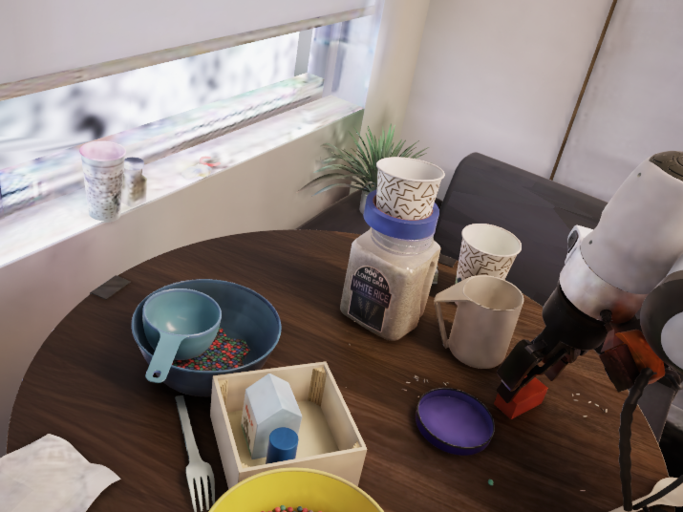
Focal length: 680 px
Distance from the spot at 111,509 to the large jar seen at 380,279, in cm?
I get 41.8cm.
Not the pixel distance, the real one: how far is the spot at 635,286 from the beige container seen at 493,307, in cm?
Close to 28.4cm.
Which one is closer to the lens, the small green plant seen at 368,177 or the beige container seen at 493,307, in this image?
The beige container, it seems.
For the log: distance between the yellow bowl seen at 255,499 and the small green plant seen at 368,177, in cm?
roughly 158.5cm
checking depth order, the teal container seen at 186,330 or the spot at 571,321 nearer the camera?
The spot at 571,321 is nearer.
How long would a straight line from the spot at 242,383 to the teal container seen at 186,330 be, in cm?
~13.7cm
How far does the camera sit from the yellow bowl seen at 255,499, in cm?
Looks like 63.0cm.
